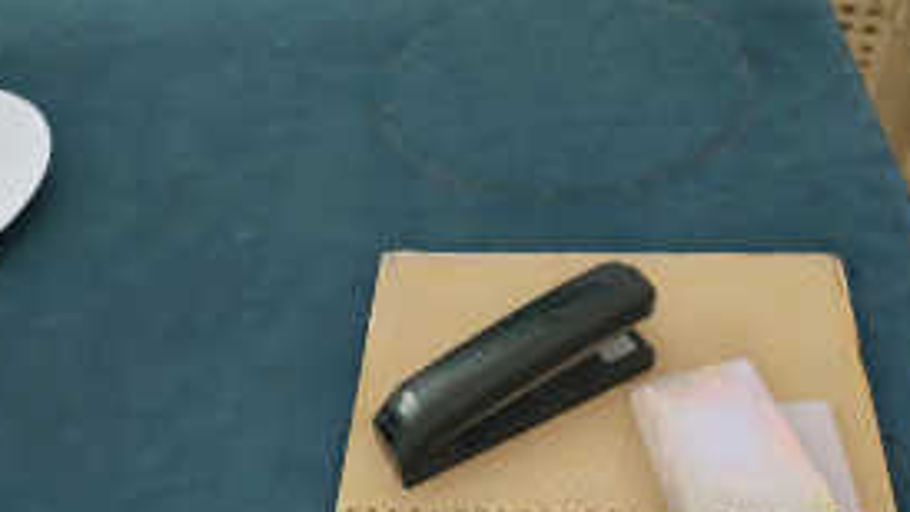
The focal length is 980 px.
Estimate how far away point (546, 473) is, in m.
0.387
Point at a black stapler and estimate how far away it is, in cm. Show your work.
Location: (413, 423)
Edge pixels: (375, 441), (657, 301)
Size in pixels = √((657 − 375)² + (441 − 301)²) = 315 px
Actual size ≈ 12.3 cm
Distance = focal length × actual size ÷ size in pixels = 980 × 12.3 ÷ 315 = 38.3 cm
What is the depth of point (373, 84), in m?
0.613
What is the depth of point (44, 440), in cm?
43.8
